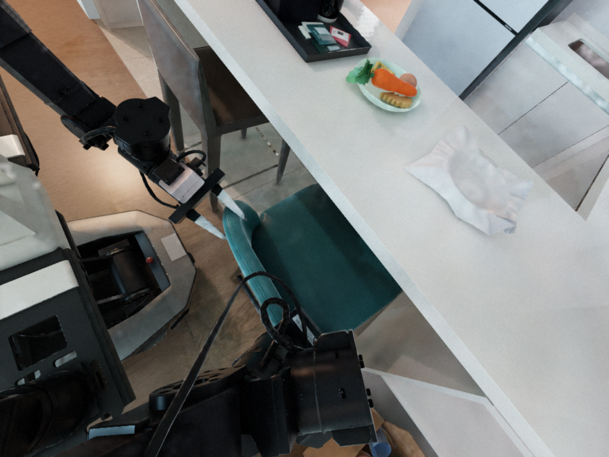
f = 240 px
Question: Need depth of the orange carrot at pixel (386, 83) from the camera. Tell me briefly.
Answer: Depth: 58 cm.

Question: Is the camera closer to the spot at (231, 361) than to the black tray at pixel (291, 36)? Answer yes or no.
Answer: no

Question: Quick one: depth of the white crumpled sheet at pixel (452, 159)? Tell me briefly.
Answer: It's about 57 cm away.

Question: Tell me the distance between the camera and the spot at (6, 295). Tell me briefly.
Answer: Close to 38 cm.

